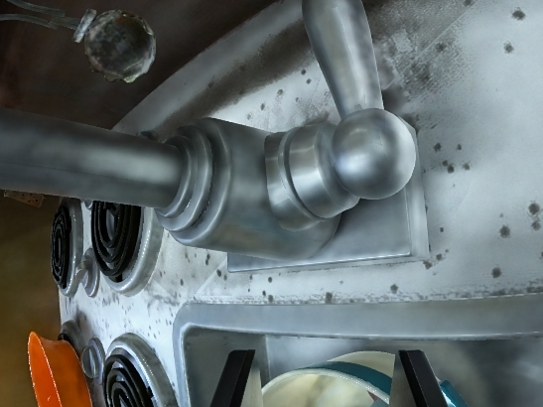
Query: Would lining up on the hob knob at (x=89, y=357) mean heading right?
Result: no
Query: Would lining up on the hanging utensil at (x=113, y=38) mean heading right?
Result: no
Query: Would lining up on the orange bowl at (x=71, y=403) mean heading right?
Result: no
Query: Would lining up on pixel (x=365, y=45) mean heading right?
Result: yes
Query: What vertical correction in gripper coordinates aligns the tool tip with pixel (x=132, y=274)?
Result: down by 35 mm
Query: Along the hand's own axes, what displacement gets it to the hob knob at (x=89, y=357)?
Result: left by 237 mm; down by 144 mm; forward by 188 mm
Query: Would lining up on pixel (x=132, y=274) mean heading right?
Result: no
